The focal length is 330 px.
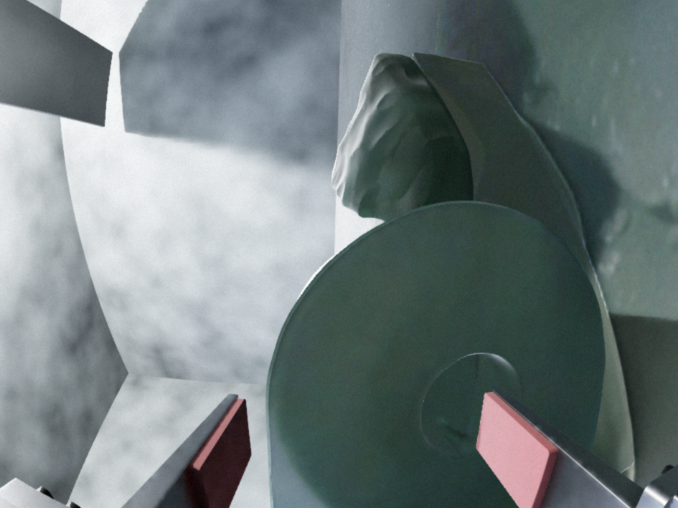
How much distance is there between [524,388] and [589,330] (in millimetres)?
43

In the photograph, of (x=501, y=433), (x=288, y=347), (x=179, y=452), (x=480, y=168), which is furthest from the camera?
(x=480, y=168)

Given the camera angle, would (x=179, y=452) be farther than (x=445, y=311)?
No

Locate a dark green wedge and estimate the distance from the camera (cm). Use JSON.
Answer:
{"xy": [404, 165], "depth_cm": 29.4}

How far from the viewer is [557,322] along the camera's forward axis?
115mm

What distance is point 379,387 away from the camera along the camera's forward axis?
4.19 inches

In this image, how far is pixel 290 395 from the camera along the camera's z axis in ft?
0.342

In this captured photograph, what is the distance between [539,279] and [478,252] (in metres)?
0.031

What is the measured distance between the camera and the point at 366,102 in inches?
15.27

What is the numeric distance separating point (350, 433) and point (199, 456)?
59 millimetres

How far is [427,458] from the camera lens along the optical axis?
0.351 feet

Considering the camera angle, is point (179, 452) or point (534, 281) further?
point (534, 281)

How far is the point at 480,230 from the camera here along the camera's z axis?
4.46 inches

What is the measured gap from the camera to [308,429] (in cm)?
10.4

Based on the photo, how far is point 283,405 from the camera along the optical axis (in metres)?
0.104

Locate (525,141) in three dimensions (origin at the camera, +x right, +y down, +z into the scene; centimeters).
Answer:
(21.2, -12.8, 31.8)

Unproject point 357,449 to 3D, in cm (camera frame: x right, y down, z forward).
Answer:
(0.7, 7.1, 10.5)

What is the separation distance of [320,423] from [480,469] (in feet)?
0.239
